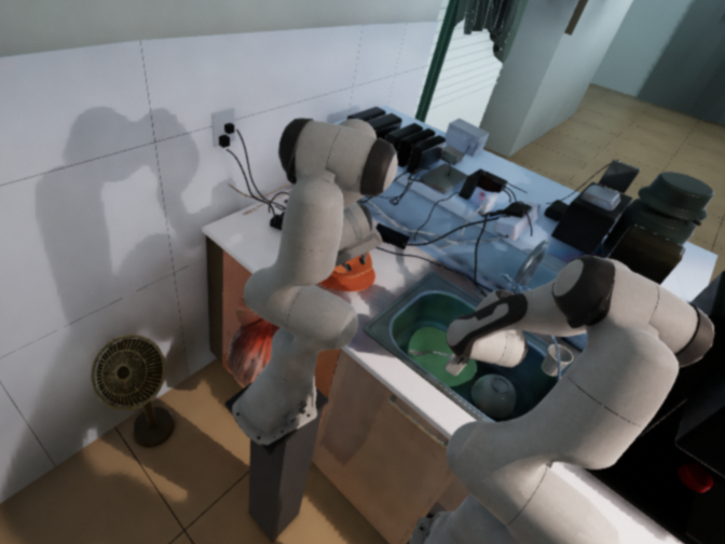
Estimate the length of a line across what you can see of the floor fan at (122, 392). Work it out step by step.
Actual size ≈ 21.3 cm
Endpoints: (98, 397), (160, 387)
Size in the image = sqrt((160 - 98)^2 + (397 - 387)^2) = 63 px
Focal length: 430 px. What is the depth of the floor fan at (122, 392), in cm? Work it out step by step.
Depth = focal length * actual size / size in the image = 430 * 21.3 / 63 = 145.4 cm
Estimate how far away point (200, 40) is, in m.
1.223
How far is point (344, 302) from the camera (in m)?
0.864
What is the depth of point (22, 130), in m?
1.015
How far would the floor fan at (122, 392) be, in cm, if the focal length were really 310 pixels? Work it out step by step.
Depth = focal length * actual size / size in the image = 310 * 21.3 / 63 = 104.8 cm
